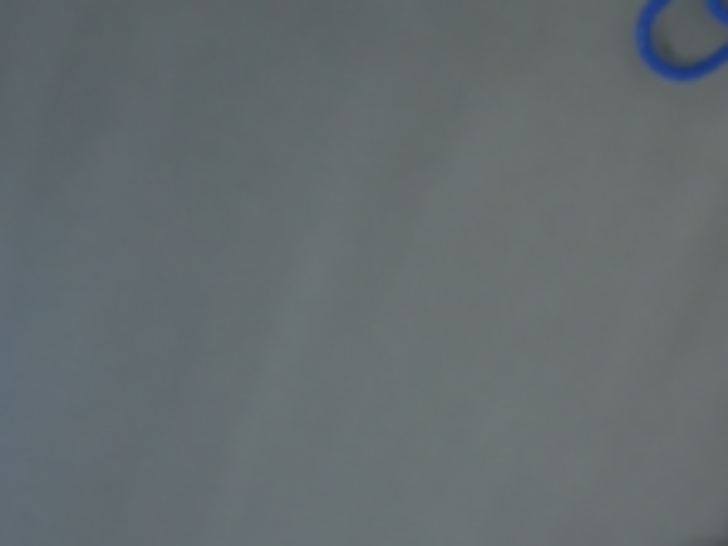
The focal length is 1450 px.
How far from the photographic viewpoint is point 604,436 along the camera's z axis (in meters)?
0.185

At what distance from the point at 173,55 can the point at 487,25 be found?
0.119ft

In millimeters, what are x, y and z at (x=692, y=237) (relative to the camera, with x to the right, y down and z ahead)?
(40, -4, 173)

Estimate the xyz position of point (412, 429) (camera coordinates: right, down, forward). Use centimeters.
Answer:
(0.6, 2.0, 18.8)

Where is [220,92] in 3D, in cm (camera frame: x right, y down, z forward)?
(-1.6, -2.1, 17.4)

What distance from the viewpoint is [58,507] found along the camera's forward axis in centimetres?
19.8

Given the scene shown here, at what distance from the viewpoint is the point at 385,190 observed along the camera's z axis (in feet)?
0.577

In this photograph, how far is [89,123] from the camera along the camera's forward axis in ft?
0.582

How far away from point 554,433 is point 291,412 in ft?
0.111

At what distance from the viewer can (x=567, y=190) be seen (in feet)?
0.567

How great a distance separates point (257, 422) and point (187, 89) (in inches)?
1.73

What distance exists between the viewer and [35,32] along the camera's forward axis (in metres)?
0.174

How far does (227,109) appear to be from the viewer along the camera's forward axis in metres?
0.174

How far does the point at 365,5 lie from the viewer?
0.168 m

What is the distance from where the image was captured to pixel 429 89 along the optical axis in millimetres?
170
